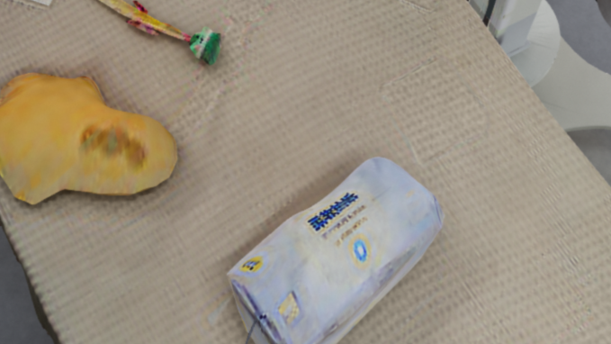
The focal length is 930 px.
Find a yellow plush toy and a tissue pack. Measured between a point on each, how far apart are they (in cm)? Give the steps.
Yellow plush toy: pixel (47, 138), depth ~ 98.6 cm
Tissue pack: pixel (334, 285), depth ~ 88.4 cm
Gap in the image plane ~ 33.7 cm
Depth gap = 98.6 - 88.4 = 10.2 cm
Total distance = sqrt(gap in the image plane**2 + depth gap**2) = sqrt(33.7**2 + 10.2**2) = 35.2 cm
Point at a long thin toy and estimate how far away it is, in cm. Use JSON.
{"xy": [208, 49], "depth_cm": 104.9}
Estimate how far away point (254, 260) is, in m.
0.90
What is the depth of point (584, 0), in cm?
195.0
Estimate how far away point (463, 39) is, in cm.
110.1
